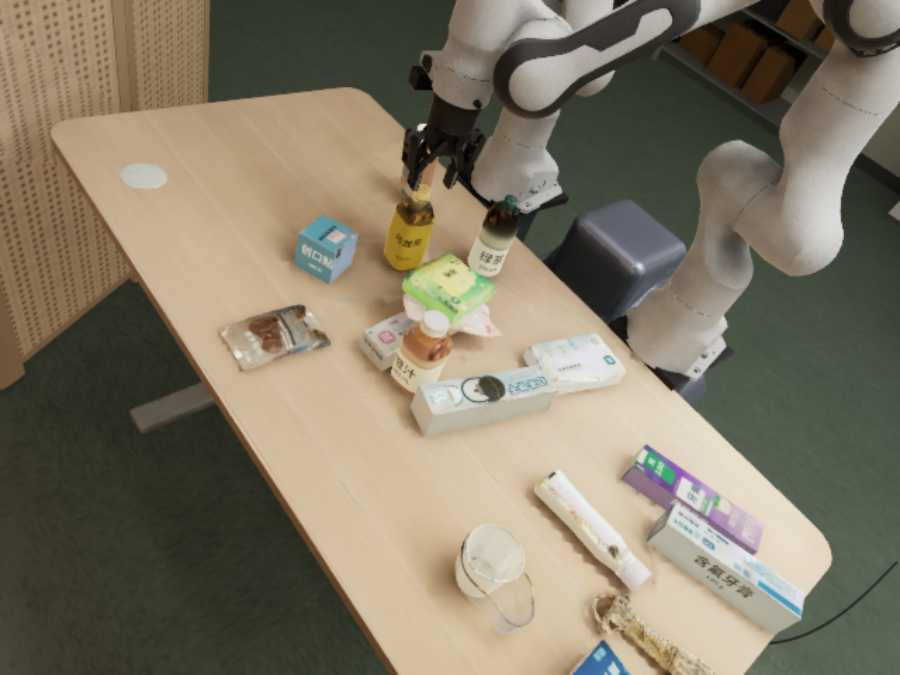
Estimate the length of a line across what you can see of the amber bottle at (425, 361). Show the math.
True size ≈ 7.1 cm
Edges: (398, 349), (441, 369)
Size in the image = √((441 − 398)² + (369 − 349)²) = 47 px
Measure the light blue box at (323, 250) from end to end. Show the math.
True size ≈ 9.8 cm
Edges: (311, 274), (338, 223)
Size in the image = √((338 − 311)² + (274 − 223)²) = 58 px
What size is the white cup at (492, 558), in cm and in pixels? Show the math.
True size ≈ 7.4 cm
Edges: (476, 527), (506, 582)
Size in the image = √((506 − 476)² + (582 − 527)²) = 63 px
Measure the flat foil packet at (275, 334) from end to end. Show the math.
True size ≈ 13.9 cm
Edges: (230, 348), (317, 323)
Size in the image = √((317 − 230)² + (348 − 323)²) = 91 px
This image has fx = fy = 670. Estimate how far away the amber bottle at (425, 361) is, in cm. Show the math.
Distance from the camera = focal length × true size ÷ size in the image = 670 × 7.1 ÷ 47 = 101.2 cm
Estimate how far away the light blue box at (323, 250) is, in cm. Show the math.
Distance from the camera = focal length × true size ÷ size in the image = 670 × 9.8 ÷ 58 = 113.2 cm
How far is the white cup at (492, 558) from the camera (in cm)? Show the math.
Distance from the camera = focal length × true size ÷ size in the image = 670 × 7.4 ÷ 63 = 78.7 cm
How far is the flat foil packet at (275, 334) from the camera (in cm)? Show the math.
Distance from the camera = focal length × true size ÷ size in the image = 670 × 13.9 ÷ 91 = 102.3 cm
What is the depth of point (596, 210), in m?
1.498
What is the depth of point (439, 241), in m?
1.311
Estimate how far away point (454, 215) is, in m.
1.381
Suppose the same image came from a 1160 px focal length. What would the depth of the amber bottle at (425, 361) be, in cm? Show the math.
Distance from the camera = focal length × true size ÷ size in the image = 1160 × 7.1 ÷ 47 = 175.2 cm
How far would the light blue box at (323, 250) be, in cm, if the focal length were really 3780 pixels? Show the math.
Distance from the camera = focal length × true size ÷ size in the image = 3780 × 9.8 ÷ 58 = 638.7 cm
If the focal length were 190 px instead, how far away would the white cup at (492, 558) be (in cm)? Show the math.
Distance from the camera = focal length × true size ÷ size in the image = 190 × 7.4 ÷ 63 = 22.3 cm
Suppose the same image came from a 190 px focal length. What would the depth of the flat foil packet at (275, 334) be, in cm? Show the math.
Distance from the camera = focal length × true size ÷ size in the image = 190 × 13.9 ÷ 91 = 29.0 cm
